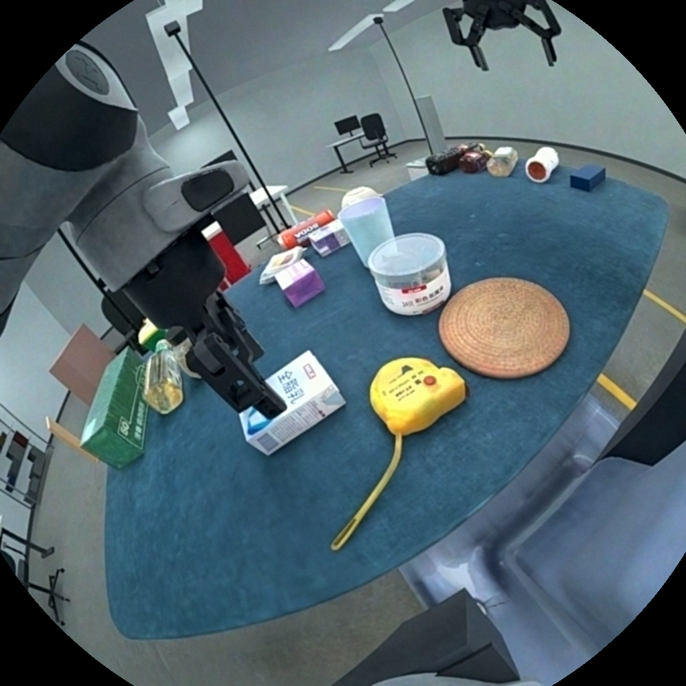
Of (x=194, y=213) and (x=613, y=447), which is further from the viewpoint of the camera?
(x=613, y=447)

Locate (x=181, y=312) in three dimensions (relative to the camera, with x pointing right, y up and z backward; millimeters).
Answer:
(-109, 21, -164)

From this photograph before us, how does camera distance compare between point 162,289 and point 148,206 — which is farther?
point 162,289

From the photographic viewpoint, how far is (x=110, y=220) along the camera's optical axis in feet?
0.35

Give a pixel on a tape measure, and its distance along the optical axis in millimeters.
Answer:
(408, 393), 229 millimeters

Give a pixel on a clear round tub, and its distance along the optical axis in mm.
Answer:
(427, 295), 320 mm

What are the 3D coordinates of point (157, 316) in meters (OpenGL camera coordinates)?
(-0.128, 0.018, -0.162)

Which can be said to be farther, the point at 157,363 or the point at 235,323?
the point at 157,363

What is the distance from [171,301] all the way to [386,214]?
0.35 metres

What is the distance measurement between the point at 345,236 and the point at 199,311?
17.76 inches

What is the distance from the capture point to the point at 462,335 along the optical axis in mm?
282

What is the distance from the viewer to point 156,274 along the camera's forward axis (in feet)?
0.50

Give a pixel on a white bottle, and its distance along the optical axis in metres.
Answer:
(543, 164), 0.435 metres

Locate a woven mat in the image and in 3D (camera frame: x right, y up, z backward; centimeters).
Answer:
(486, 341), at (15.0, 0.1, -26.4)

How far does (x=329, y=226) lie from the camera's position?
0.58 meters

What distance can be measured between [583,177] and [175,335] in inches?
34.83

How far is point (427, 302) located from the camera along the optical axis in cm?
32.7

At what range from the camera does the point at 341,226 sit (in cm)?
55.3

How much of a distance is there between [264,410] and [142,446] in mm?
355

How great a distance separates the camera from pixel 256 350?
0.973ft

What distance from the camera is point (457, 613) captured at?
0.20 meters
